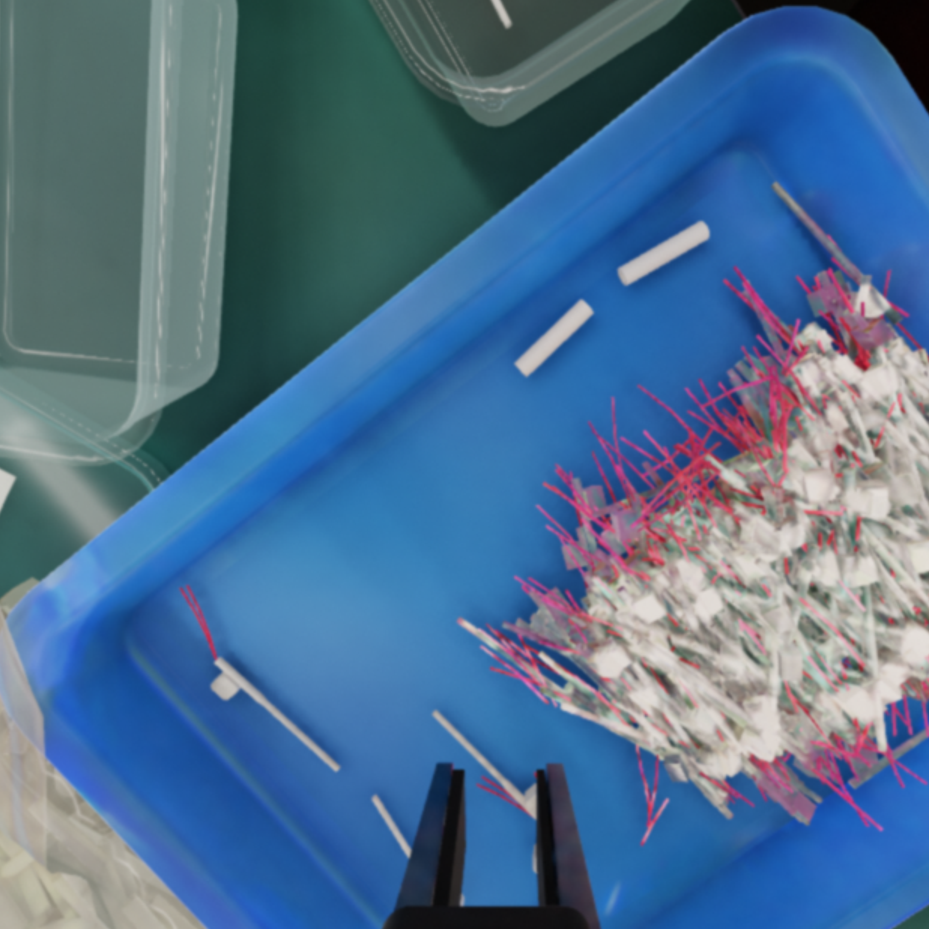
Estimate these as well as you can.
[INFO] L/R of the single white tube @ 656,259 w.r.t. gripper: right
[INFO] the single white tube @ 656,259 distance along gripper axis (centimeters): 6.6
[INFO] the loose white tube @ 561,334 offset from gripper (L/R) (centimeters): right: 2.0
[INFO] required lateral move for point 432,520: left
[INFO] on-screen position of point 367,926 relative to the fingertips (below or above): below
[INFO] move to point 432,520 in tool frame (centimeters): left: 2.6, then up: 5.6, then forward: 7.0
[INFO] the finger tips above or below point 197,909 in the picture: above
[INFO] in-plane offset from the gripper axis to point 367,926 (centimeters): left: 5.2, then down: 10.1
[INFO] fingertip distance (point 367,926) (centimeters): 12.7
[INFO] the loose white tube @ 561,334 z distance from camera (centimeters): 18.2
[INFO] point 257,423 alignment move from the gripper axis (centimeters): left: 7.1, then up: 9.4
